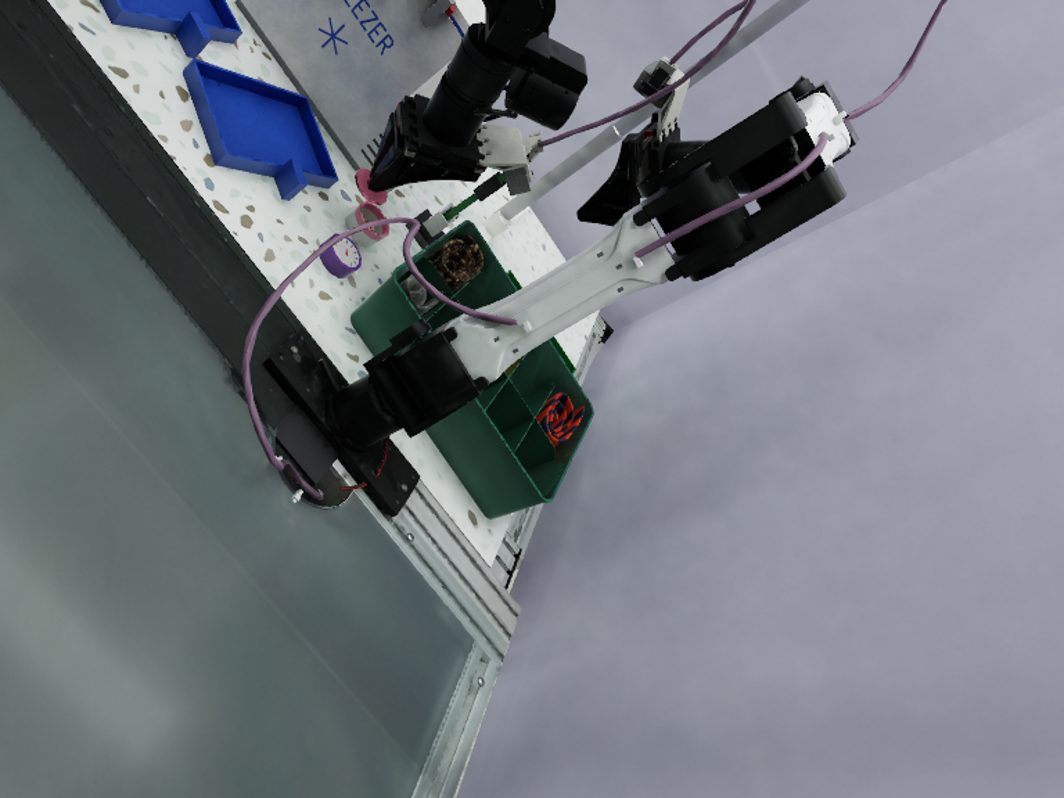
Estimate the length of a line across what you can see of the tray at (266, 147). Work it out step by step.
Physical size ~ 15.0 cm
Edges: (239, 73), (287, 200)
Apparent size = sqrt((287 - 239)**2 + (200 - 73)**2) = 136 px
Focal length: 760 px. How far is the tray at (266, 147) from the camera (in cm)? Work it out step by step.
Distance = focal length * physical size / apparent size = 760 * 15.0 / 136 = 83.8 cm
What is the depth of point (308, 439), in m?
0.71
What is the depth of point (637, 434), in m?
1.02
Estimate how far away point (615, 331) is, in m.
1.44
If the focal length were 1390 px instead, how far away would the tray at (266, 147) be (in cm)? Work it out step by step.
Distance = focal length * physical size / apparent size = 1390 * 15.0 / 136 = 153.3 cm
